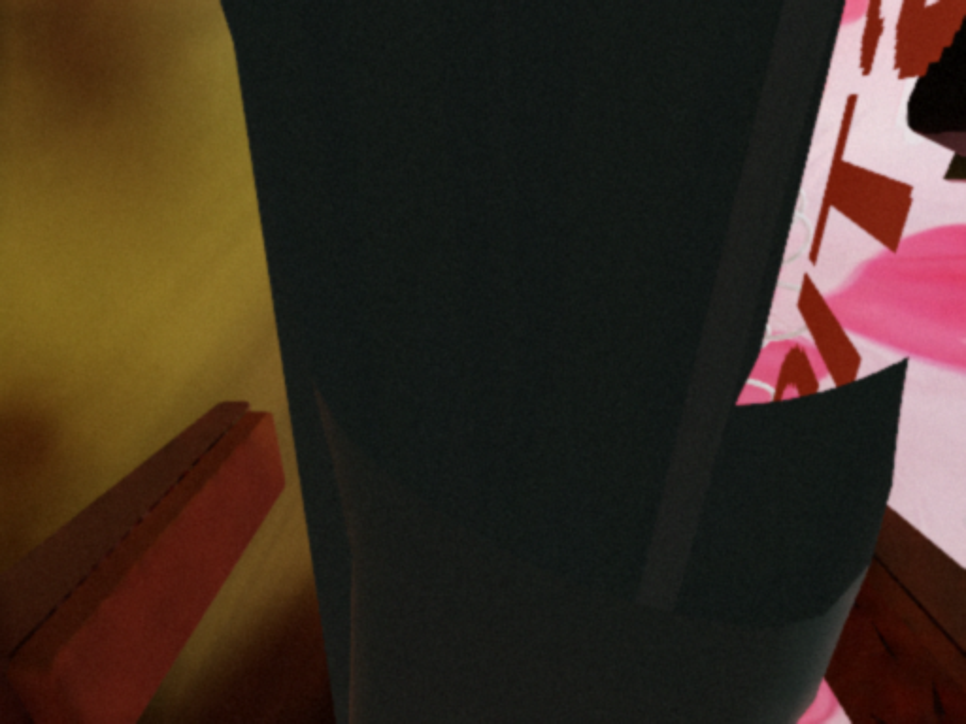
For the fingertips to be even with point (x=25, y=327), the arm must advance 0.008 metres.
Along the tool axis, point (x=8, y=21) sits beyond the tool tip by 0.019 metres.
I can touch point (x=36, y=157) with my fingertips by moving 0.064 metres to the left, 0.036 metres up and 0.017 metres forward.
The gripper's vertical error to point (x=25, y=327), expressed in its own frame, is 0.014 metres up.
